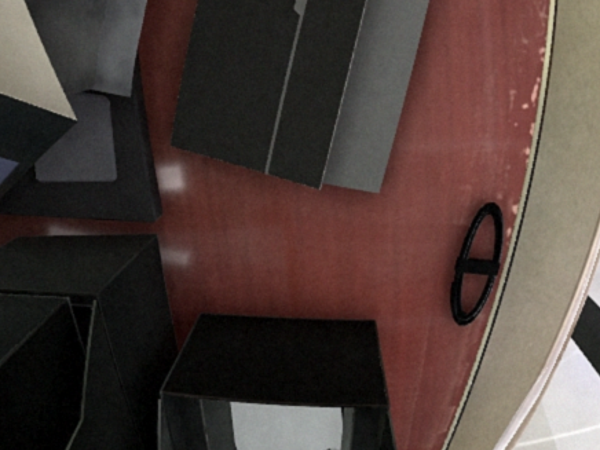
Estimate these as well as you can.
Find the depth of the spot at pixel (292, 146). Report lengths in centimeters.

17.4cm from the camera.

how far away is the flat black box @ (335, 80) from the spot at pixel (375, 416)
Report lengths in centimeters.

approx 14.2cm

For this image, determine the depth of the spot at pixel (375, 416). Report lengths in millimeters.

Its depth is about 180mm.

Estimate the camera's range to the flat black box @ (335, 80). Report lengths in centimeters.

Its depth is about 16.2cm.

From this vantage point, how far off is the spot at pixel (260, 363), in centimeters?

It's about 18.9cm away.

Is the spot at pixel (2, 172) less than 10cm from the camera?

no

